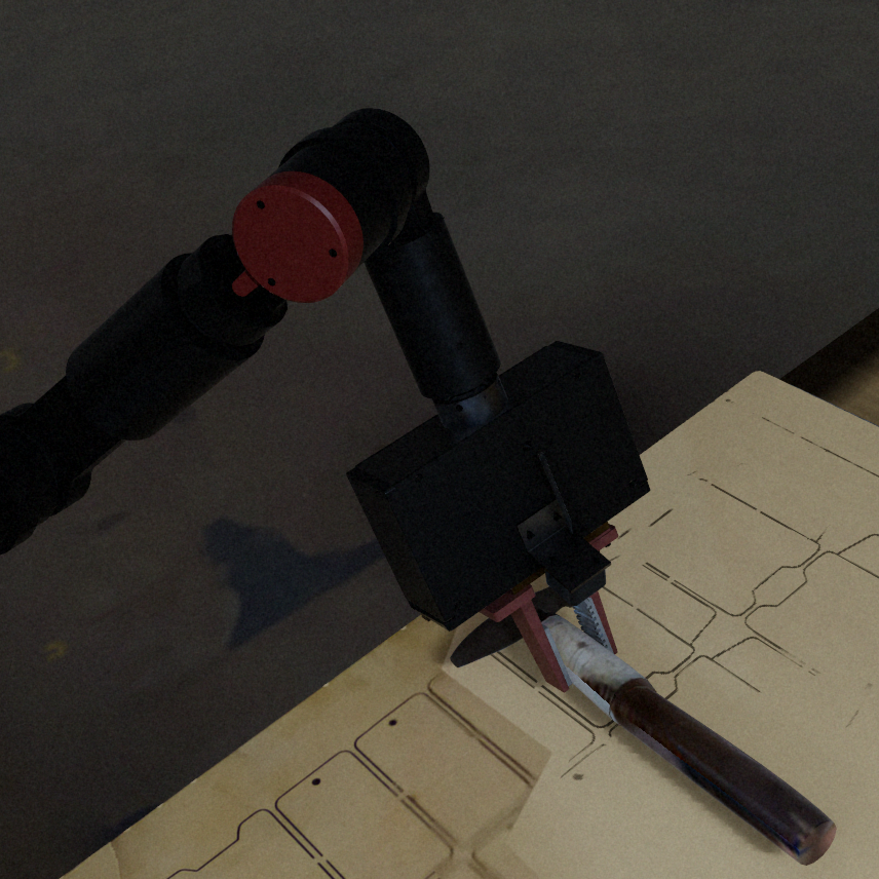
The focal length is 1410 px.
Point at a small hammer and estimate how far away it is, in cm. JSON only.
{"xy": [596, 677], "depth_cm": 76.8}
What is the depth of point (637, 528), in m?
0.932
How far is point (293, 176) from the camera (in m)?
0.584
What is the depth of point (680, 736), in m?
0.726
